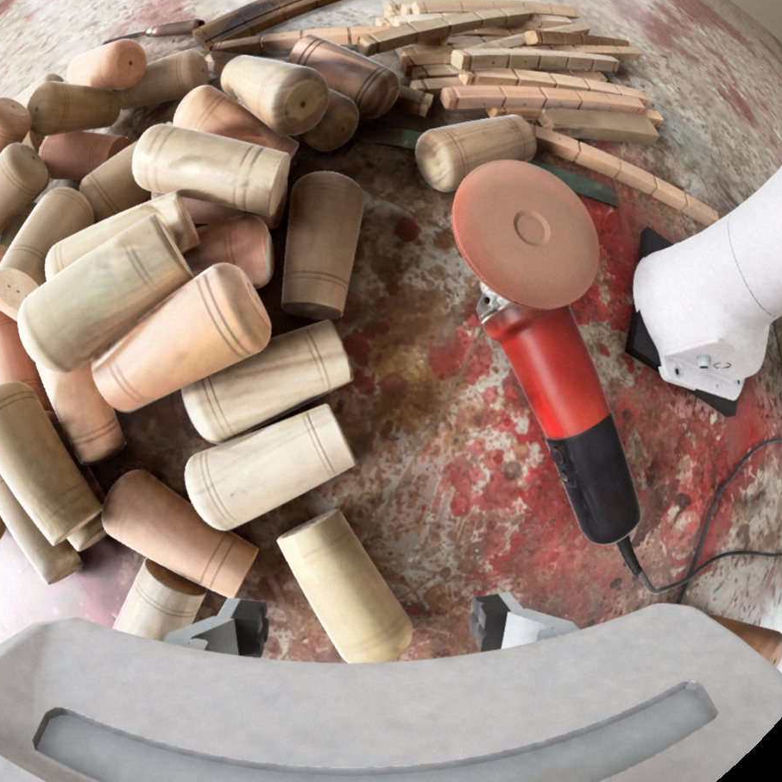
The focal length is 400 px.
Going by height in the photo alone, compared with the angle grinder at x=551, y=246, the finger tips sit lower.
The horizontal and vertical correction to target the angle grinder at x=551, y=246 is 14.4 cm right and 19.2 cm up.
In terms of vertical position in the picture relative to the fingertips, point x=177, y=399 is further up.
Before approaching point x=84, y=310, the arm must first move 17.9 cm left and 13.5 cm up.
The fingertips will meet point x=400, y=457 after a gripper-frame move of 3.6 cm right, 2.9 cm up and 20.2 cm forward.
